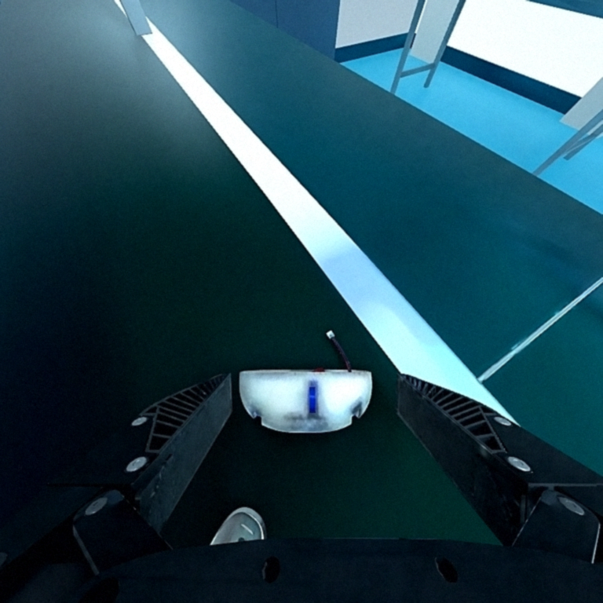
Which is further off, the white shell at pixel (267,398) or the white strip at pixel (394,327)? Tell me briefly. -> That's the white strip.
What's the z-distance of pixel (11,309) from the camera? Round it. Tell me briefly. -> Depth: 18 centimetres.
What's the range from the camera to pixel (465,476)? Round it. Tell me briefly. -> It's roughly 7 centimetres from the lens.
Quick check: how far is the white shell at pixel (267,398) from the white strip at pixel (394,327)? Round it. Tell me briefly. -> Best guess: 13 centimetres.
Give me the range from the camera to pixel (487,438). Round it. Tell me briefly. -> It's about 7 centimetres away.
